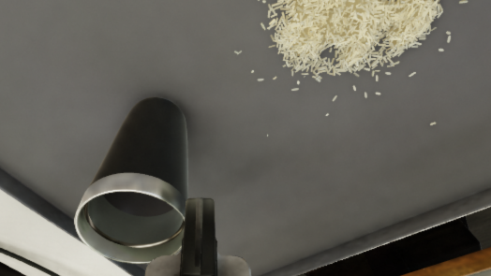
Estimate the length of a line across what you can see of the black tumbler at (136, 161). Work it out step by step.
Actual size ≈ 14.0 cm
Opposite edges: (124, 262), (144, 99)
Size in the image = sqrt((144 - 124)^2 + (262 - 99)^2) = 164 px
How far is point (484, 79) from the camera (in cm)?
29.2
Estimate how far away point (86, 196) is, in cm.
18.6
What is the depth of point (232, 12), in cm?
25.5
